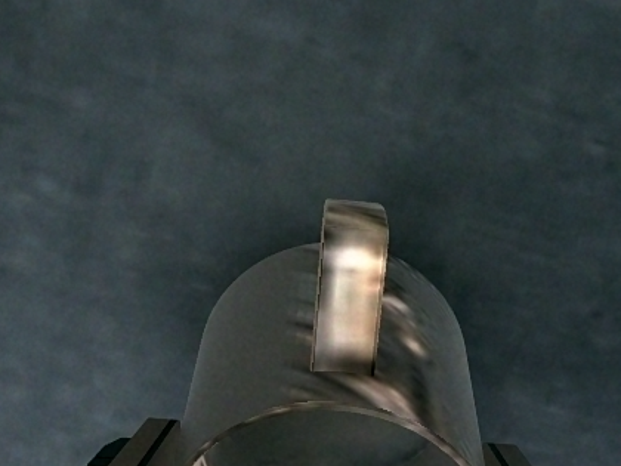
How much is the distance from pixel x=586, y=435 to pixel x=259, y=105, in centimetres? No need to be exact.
15 centimetres

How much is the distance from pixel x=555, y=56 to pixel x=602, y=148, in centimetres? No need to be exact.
3 centimetres

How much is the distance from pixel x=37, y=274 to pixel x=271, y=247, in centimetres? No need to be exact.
7 centimetres

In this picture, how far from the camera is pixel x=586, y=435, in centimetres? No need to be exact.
20 centimetres

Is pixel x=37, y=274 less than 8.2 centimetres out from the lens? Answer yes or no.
No

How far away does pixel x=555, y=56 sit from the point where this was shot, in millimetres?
171 millimetres

